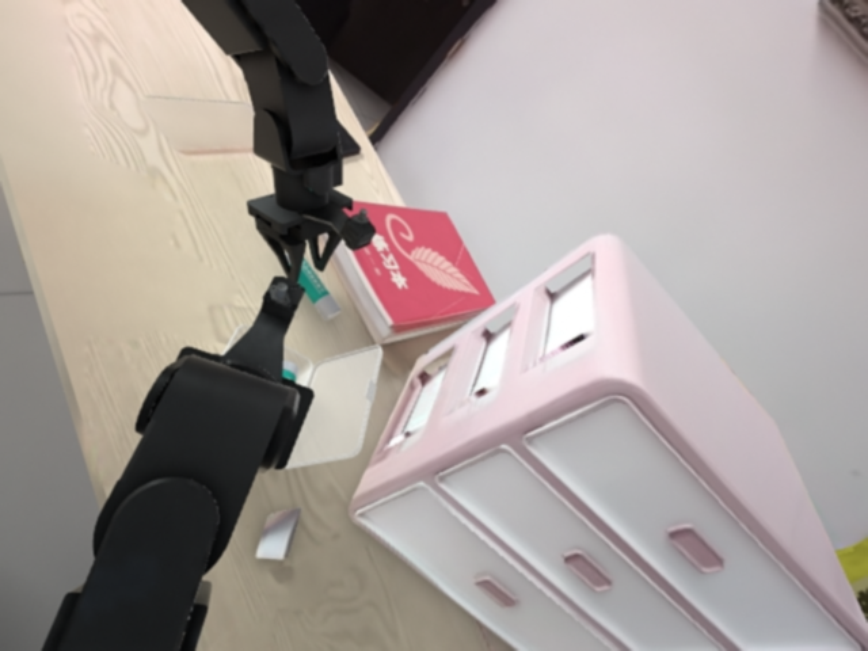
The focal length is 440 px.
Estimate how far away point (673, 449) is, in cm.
28.6
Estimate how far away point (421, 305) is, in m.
0.64
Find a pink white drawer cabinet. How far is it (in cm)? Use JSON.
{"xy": [539, 457], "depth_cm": 32.6}
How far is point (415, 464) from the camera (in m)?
0.40
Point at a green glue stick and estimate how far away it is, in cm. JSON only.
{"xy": [309, 281], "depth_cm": 55.8}
